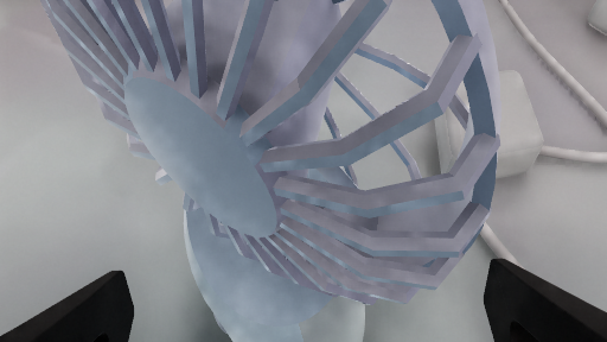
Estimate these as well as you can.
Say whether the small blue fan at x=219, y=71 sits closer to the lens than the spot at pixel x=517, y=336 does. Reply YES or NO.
YES
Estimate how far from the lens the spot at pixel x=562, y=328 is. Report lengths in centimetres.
It's roughly 8.2 cm from the lens.
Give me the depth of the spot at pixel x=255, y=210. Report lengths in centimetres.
That's 5.3 cm.
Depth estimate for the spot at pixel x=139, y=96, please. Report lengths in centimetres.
5.1 cm from the camera.
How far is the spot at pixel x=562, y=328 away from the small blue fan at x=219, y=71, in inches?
Just about 2.9 in.
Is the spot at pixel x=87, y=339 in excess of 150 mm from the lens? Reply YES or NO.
NO
